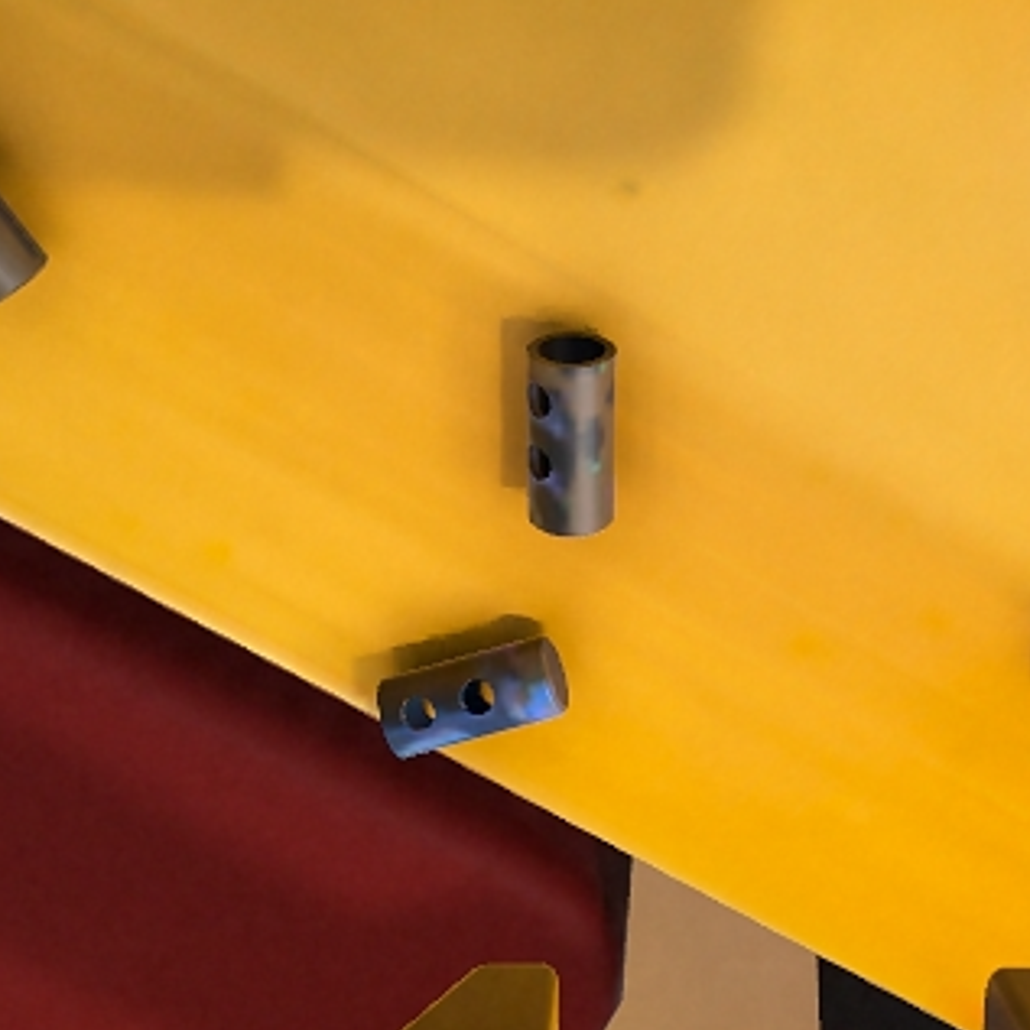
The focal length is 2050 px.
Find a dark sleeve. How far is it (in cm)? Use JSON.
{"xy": [557, 469], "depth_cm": 19.3}
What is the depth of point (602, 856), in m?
0.509
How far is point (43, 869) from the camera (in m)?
0.488
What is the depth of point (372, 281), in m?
0.195
